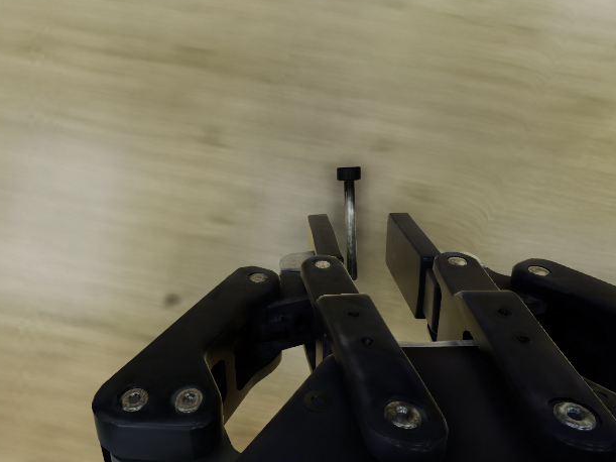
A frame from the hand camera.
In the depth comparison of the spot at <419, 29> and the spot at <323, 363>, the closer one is the spot at <323, 363>.
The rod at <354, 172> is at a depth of 182 mm.
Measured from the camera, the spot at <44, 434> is 191 mm away.
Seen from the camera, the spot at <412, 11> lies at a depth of 188 mm.
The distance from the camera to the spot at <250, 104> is 185 mm.
